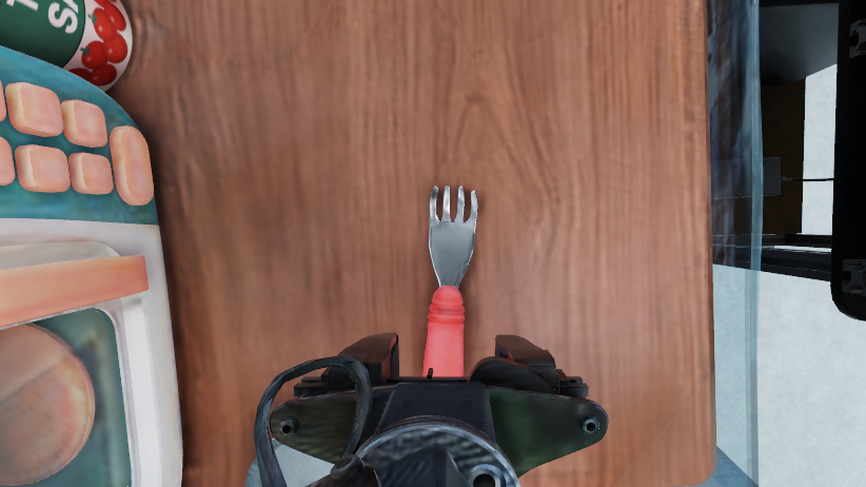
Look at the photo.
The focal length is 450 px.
Question: How far should I advance the hand so its fingertips are level with the fork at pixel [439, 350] in centimetres? Roughly is fine. Digits only.
Answer: 3

Question: In the eye-in-hand camera, how far vertically is the spot at pixel [192, 436] from the gripper's approach line in centimetres? Roughly is fine. Digits only. Count down as positive.
Answer: 6

Question: Operator check: the spot at pixel [138, 398] left or right of TCP?
Answer: left

Question: Give the along-axis distance from the fingertip plane to the spot at pixel [192, 436]. Report lengths in centimetres. Roughly is fine. Digits only.
Answer: 5

Question: Does the end effector have to travel left to line up with the spot at pixel [192, 436]?
Answer: yes

Question: How far must you still advance to be level with the spot at pixel [138, 398] in centimetres? Roughly is fine. Digits only.
Answer: 2

